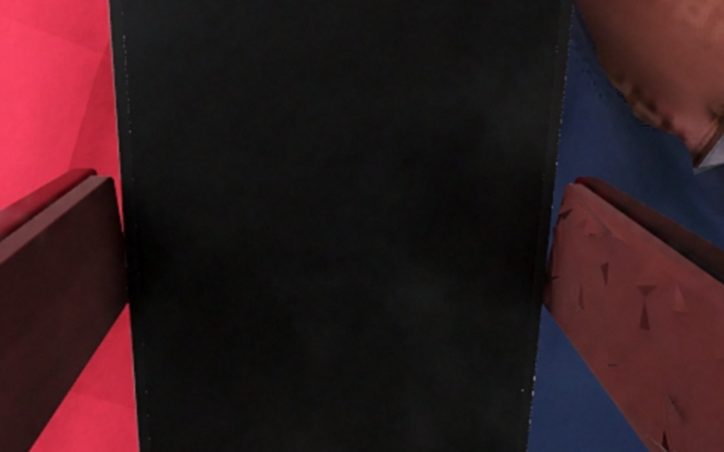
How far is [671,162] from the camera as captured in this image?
0.819ft

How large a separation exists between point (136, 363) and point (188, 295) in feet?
0.049

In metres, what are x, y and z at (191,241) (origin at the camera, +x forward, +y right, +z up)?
(0.073, -0.027, -0.002)

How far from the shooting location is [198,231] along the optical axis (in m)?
0.073

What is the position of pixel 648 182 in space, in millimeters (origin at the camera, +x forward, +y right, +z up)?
(231, 131, 20)

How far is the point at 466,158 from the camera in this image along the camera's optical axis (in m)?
0.074

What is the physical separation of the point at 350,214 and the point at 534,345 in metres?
0.037

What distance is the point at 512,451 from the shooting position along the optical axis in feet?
0.279

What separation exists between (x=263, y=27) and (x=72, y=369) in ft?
0.171

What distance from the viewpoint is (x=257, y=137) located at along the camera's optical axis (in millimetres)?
71

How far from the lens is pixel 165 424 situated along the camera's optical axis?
0.260 ft

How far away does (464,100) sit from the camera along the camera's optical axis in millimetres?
72

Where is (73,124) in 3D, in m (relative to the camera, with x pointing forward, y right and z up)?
(0.139, -0.086, 0.030)

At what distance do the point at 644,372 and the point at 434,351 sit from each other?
3.1 centimetres

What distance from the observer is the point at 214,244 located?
0.241ft

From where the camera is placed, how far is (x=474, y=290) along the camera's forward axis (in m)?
0.078

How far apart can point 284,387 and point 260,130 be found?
0.042 meters
